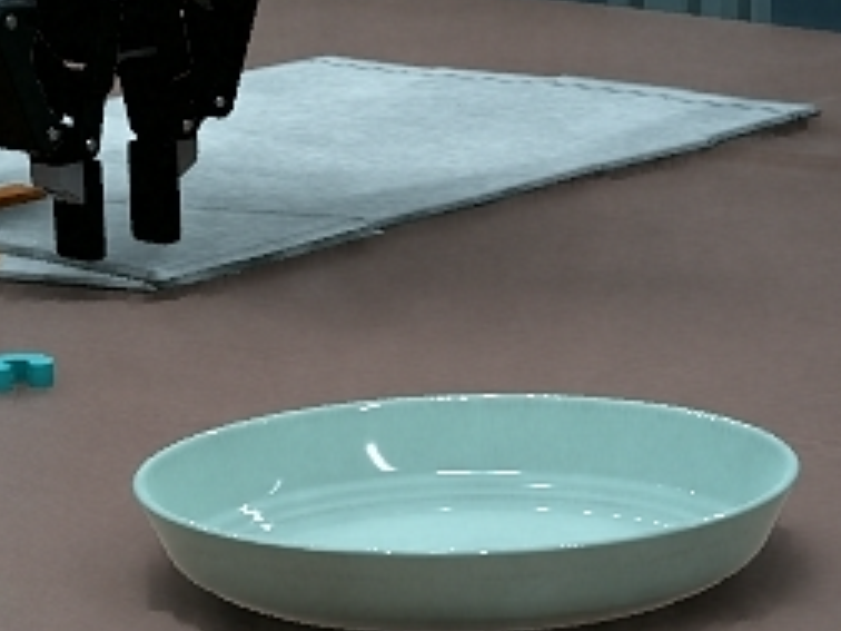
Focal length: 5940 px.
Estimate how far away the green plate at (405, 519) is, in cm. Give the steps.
True span ≈ 18.4 cm
Opposite edges: (146, 514), (777, 514)
Apparent span = 777 - 146 = 631 px
Distance from the camera = focal length × true span / apparent span = 5940 × 18.4 / 631 = 173.2 cm
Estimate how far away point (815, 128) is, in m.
2.471
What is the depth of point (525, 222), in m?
2.307
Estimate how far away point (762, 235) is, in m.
2.265
